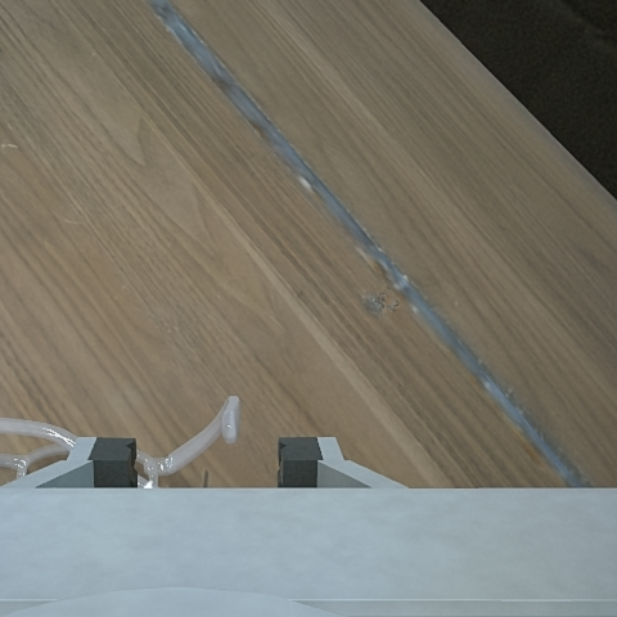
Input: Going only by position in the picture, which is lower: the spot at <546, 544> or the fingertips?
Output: The spot at <546, 544>.
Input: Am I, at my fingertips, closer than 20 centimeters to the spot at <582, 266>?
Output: No.
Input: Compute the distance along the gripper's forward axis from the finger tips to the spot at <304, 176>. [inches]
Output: About 12.6 inches.
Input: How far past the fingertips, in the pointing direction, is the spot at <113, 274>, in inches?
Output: About 8.2 inches.
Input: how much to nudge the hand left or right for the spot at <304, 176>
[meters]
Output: 0.056 meters to the right.
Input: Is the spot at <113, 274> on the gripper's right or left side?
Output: Left.
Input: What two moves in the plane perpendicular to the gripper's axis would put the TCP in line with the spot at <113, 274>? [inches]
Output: 2.1 inches to the left, then 0.4 inches up.
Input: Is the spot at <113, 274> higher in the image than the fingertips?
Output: Yes.
